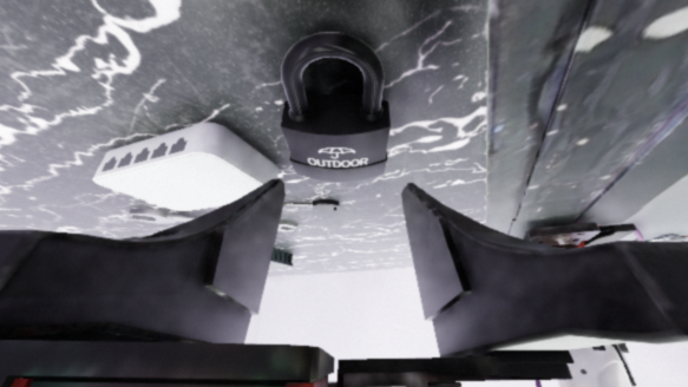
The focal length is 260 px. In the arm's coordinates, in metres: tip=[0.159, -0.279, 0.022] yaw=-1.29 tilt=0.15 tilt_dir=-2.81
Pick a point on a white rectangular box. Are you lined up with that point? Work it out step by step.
White rectangular box: pixel (185, 165)
Where the gripper would land: (342, 167)
Gap right in the picture ≈ -0.092 m
Gap up in the picture ≈ -0.010 m
Picture right, in the arm's axes = (cos(yaw), sin(yaw)) = (cos(-1.29), sin(-1.29)) = (0.277, -0.961)
Picture up, in the arm's axes = (-sin(yaw), cos(yaw)) = (0.961, 0.277)
Move = gap right · picture right + gap up · picture up = -0.092 · (0.277, -0.961) + (-0.010) · (0.961, 0.277) = (-0.035, 0.086) m
New position = tip + move = (0.159, -0.279) + (-0.035, 0.086) = (0.124, -0.193) m
Distance to move = √((-0.035)² + 0.086²) = 0.093 m
Lined up (within 0.02 m)? 0.093 ≥ 0.02, so no
